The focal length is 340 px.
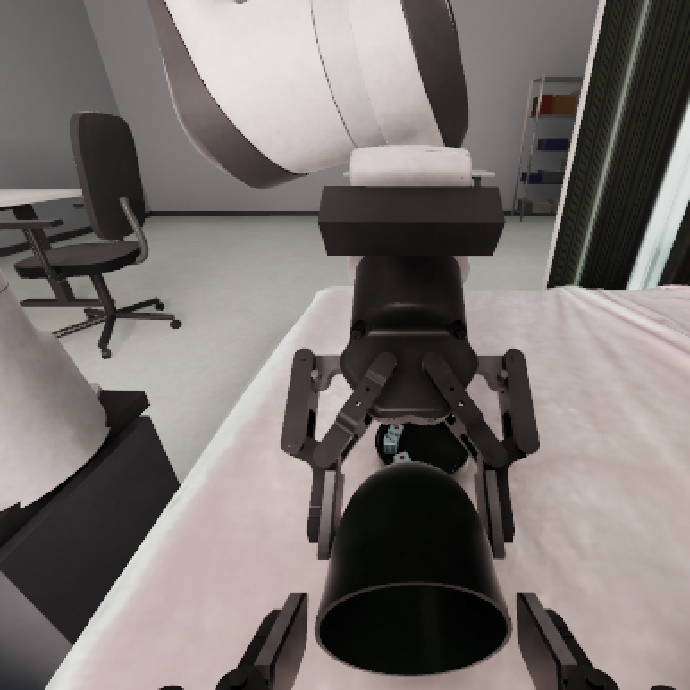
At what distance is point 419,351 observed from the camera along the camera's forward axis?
19.7cm

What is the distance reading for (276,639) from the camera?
0.127 meters

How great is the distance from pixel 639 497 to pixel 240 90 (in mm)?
386

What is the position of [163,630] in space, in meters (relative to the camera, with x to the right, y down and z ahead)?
(-0.090, 0.154, 0.226)

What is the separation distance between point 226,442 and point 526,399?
0.268 meters

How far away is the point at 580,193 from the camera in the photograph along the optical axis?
0.971 meters

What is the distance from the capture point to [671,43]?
1.885 ft

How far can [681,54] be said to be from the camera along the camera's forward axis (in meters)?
0.550

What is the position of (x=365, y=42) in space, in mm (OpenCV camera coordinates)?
(16, -154, 158)

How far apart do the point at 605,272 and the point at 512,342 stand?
739 millimetres

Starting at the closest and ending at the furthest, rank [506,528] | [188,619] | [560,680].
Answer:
[560,680]
[506,528]
[188,619]

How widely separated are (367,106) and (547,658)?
250mm

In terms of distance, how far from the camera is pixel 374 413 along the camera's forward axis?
7.52 inches

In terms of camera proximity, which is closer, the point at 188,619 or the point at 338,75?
the point at 338,75

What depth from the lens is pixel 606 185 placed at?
2.712 ft

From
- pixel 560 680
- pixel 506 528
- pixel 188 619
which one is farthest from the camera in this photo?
pixel 188 619

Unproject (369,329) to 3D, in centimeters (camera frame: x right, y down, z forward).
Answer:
(2.3, -1.3, 20.8)

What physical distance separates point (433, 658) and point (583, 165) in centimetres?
133.5

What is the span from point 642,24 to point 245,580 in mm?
1331

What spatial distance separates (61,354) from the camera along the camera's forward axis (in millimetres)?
353

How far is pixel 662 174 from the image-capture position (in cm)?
62.5

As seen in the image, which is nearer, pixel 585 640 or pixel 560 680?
pixel 560 680

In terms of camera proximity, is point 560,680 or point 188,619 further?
point 188,619
